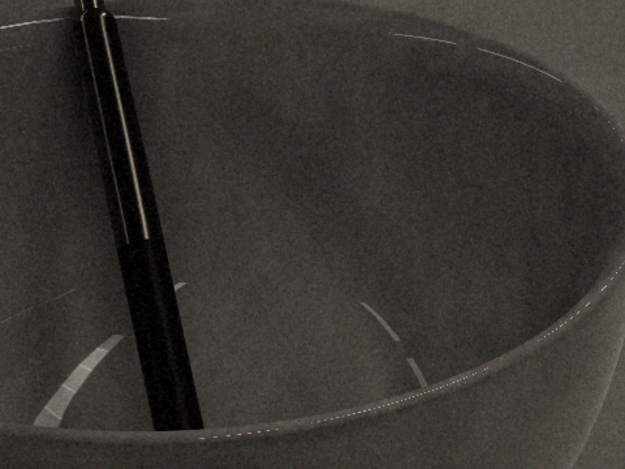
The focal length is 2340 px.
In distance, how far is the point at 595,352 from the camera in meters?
0.36

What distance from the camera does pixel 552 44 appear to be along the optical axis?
624mm

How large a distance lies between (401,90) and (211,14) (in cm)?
4.0

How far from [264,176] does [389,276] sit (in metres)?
0.03

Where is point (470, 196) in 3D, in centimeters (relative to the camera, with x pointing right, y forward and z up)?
(3.0, 44.1, 0.7)

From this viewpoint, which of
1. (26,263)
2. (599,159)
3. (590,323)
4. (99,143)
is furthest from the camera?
(26,263)

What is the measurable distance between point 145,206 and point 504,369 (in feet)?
0.35

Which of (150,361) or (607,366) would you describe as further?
(150,361)

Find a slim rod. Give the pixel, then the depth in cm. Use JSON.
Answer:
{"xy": [124, 129], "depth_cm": 42.9}

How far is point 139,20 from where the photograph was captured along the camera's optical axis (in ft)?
1.48

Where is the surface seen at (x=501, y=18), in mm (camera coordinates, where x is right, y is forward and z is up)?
(52, 639, 59)

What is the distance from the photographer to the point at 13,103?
44.9 cm

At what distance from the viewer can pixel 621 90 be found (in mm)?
599

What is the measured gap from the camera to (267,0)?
452 millimetres

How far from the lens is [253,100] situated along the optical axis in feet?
1.50

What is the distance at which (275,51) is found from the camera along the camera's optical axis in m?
0.45

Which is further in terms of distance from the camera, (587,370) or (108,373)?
(108,373)

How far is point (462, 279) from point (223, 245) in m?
0.05
